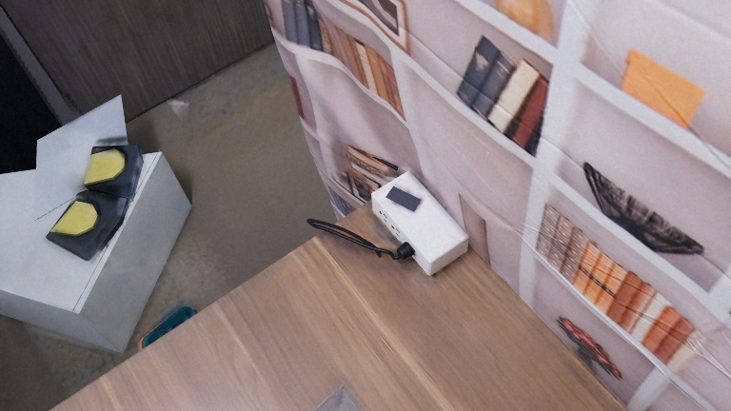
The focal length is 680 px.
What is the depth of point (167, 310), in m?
1.912
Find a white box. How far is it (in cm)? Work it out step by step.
Position in the image: (109, 209)
Edges: (33, 324), (125, 127)
Span in the image = √((125 − 33)² + (324 − 127)²) = 217 px
True span ≈ 57.8 cm
Distance from the camera = focal length × true span / span in the image = 680 × 57.8 / 217 = 181.1 cm
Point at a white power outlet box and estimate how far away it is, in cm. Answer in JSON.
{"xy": [416, 205], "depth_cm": 96.6}
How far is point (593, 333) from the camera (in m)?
0.771
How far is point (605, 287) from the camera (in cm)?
68.2
